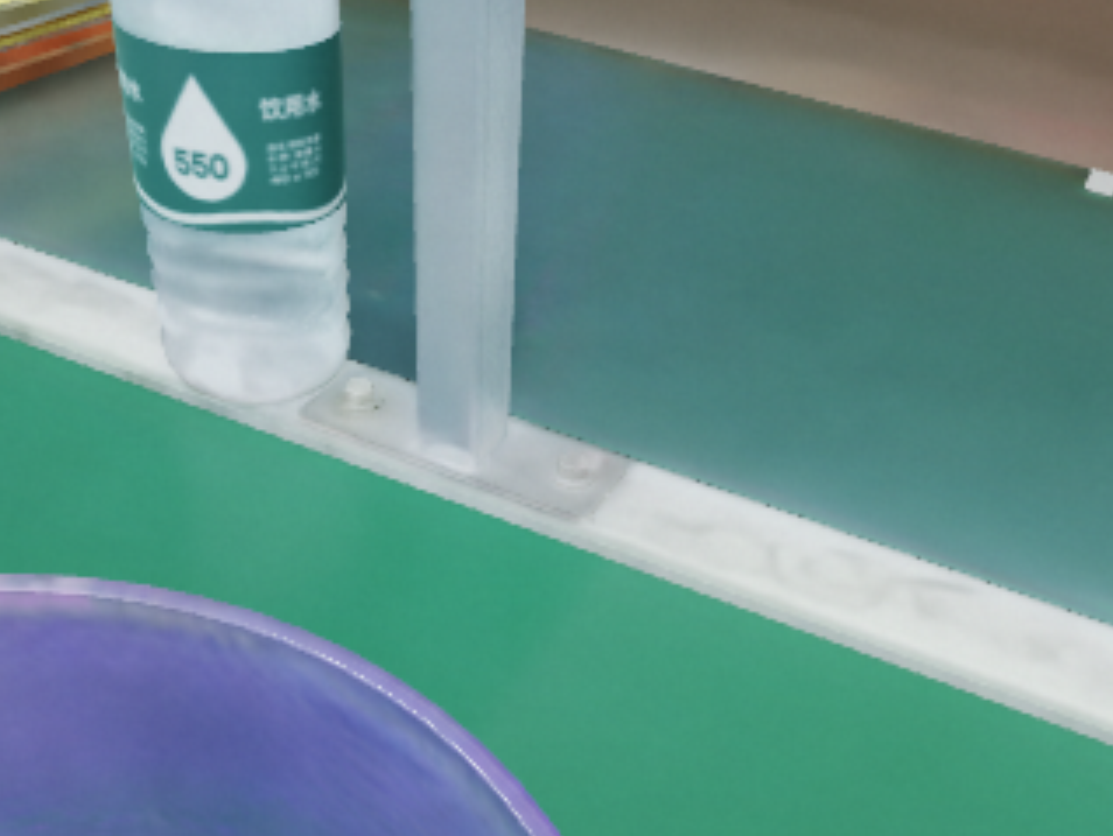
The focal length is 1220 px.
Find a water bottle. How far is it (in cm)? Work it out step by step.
Location: (271, 152)
Edge pixels: (130, 142), (346, 123)
Size in pixels = √((346 − 130)² + (142 − 123)²) = 217 px
Physical size ≈ 6.4 cm
Depth = focal length × physical size / size in pixels = 1220 × 6.4 / 217 = 36.0 cm
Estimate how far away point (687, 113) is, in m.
0.699
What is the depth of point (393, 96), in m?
0.667
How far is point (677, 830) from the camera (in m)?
0.304
